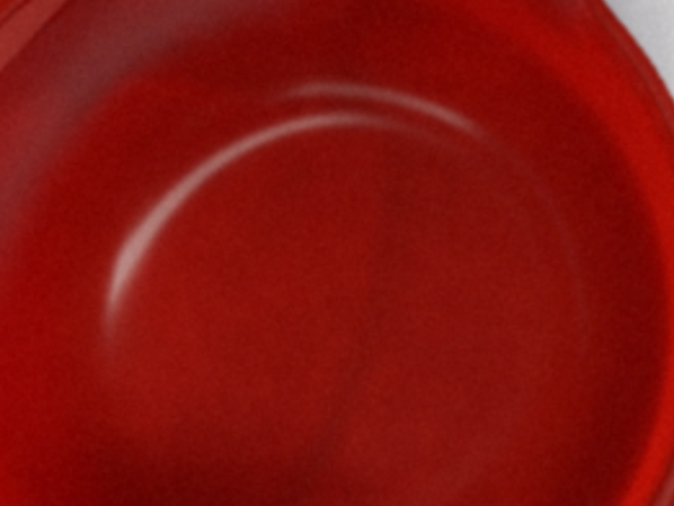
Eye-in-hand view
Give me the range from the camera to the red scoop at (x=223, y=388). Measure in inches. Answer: Estimated at 4.7in.
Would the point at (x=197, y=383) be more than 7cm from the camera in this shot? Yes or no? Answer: Yes
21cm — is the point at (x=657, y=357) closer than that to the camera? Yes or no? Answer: Yes
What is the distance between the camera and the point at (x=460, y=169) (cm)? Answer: 11.9cm, roughly.
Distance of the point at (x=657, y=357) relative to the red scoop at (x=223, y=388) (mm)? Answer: They're about 41mm apart.
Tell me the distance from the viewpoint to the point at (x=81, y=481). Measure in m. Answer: That's 0.116m.
